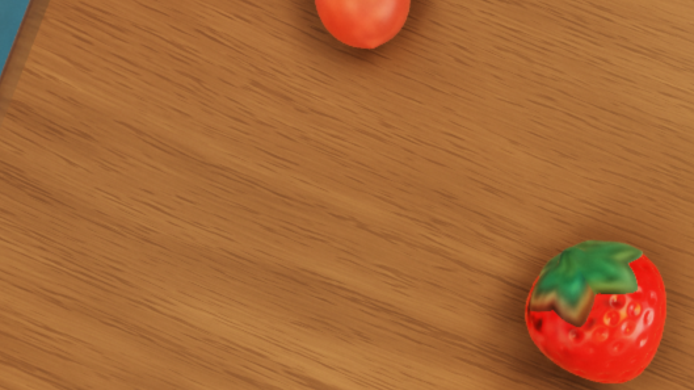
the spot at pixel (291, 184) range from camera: 28.1 cm
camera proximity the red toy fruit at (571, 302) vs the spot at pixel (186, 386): the red toy fruit at (571, 302)
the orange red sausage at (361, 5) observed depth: 25.5 cm
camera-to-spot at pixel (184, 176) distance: 28.7 cm
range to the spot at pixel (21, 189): 29.5 cm
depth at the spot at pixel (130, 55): 29.2 cm
